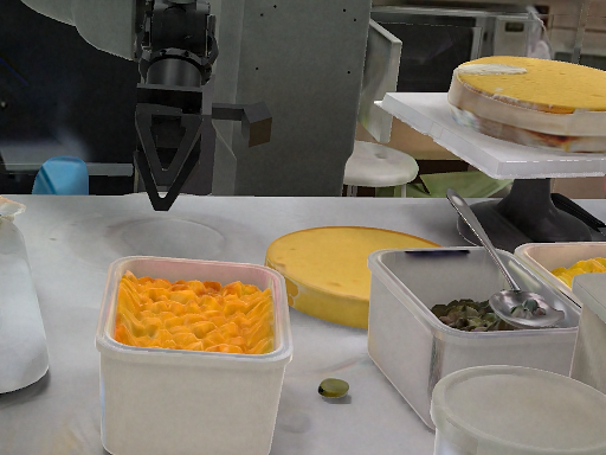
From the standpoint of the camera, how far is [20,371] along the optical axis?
1.188 m

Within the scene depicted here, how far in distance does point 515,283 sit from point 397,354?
0.457 ft

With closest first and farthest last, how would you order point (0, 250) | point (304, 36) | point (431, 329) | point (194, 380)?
point (194, 380) → point (431, 329) → point (0, 250) → point (304, 36)

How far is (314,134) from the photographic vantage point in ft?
6.479

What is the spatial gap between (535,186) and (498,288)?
355mm

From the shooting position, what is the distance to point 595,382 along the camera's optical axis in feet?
3.656

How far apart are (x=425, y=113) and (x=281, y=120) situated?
1.080 feet

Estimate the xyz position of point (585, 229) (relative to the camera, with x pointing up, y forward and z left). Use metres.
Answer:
(-0.002, 1.720, -0.356)

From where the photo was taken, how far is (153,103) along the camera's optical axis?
54.25 inches

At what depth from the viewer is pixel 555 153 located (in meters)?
1.565

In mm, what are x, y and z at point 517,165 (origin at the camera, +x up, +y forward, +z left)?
(69, 1517, -239)

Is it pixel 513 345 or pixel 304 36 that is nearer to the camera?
pixel 513 345

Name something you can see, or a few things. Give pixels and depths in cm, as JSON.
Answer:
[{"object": "yellow layer cake", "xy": [517, 113], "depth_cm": 157.3}]

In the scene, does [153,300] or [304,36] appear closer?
[153,300]

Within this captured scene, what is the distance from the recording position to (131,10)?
1.475 meters

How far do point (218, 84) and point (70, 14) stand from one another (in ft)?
1.600

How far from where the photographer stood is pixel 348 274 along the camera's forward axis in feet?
4.822

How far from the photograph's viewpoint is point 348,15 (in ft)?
6.319
